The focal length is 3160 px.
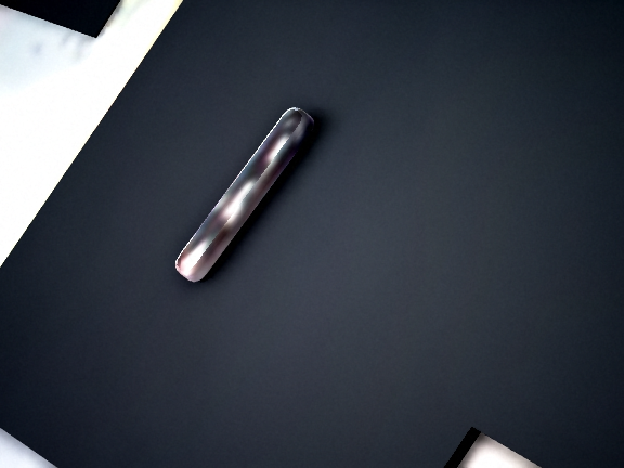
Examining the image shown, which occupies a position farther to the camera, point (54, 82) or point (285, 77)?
point (54, 82)

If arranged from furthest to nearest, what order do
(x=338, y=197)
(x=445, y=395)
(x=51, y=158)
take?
(x=51, y=158) → (x=338, y=197) → (x=445, y=395)

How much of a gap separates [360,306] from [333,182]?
0.083 m

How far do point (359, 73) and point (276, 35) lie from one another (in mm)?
72

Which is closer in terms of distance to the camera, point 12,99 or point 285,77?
point 285,77

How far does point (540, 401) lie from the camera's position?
1.451 metres

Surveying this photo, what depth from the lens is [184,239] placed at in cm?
165.1

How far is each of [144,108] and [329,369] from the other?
0.808ft

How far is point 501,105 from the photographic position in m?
1.558

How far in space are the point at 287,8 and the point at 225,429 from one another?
0.830 feet

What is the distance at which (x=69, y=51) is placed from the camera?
5.896 feet

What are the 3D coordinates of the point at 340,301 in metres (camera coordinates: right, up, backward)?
(0.014, -0.033, -1.560)

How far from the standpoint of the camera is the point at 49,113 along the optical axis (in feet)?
5.844

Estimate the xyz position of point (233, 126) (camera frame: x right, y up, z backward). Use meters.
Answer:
(-0.041, 0.057, -1.671)

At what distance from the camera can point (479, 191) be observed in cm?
153.9

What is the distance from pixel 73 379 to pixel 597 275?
32.1 centimetres

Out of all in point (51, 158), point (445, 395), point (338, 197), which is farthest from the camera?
point (51, 158)

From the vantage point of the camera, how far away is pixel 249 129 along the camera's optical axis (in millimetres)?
1662

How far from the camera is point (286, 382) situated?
1.555 meters

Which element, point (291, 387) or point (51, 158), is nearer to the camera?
point (291, 387)

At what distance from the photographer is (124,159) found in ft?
5.617

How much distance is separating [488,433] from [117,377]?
0.820 ft

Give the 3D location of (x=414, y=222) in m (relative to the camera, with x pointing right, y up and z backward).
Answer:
(0.050, 0.006, -1.555)
